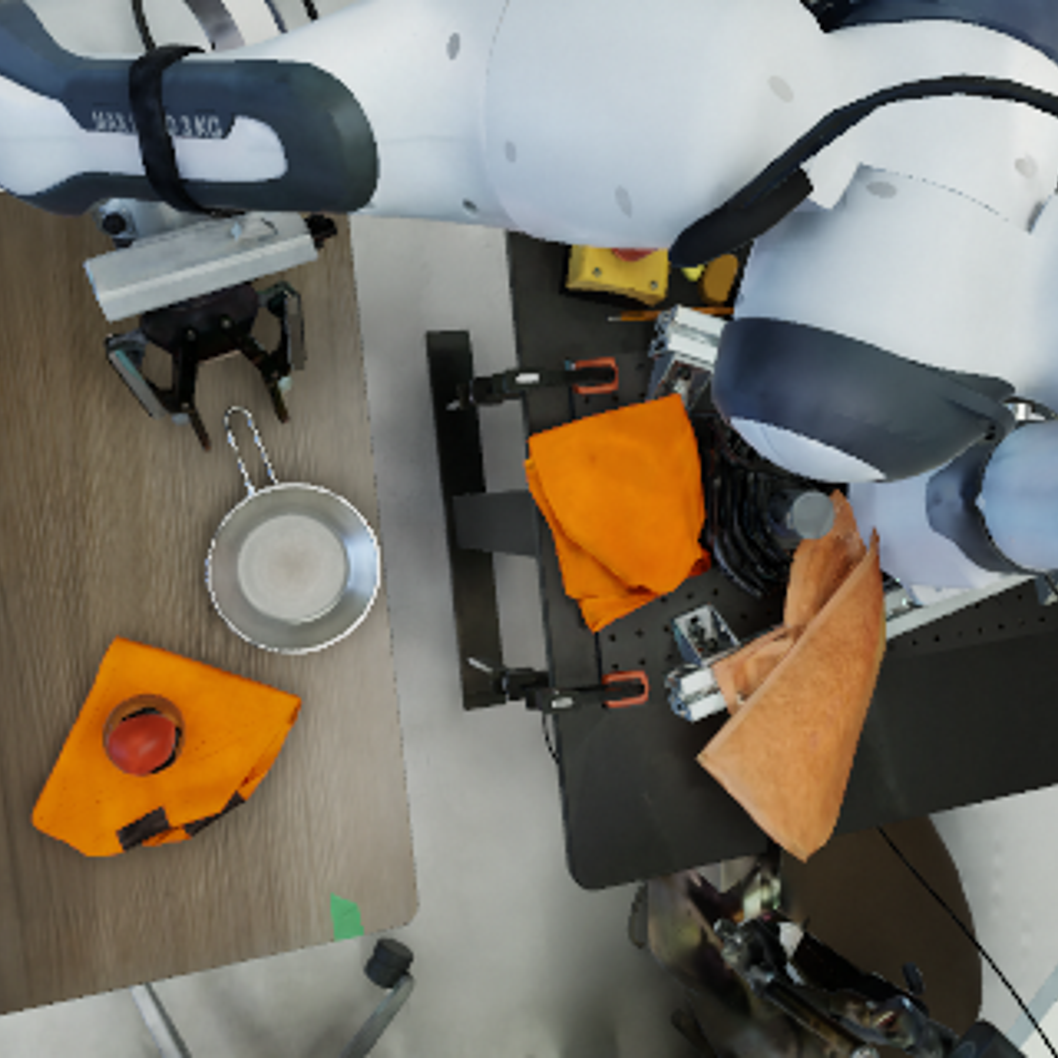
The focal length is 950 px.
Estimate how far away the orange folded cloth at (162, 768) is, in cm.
72.1
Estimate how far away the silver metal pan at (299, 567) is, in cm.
74.7
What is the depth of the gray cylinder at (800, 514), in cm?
76.8
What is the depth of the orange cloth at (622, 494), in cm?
79.6
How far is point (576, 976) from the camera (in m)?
1.598
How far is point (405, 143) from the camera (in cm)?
38.2
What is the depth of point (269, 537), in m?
0.782
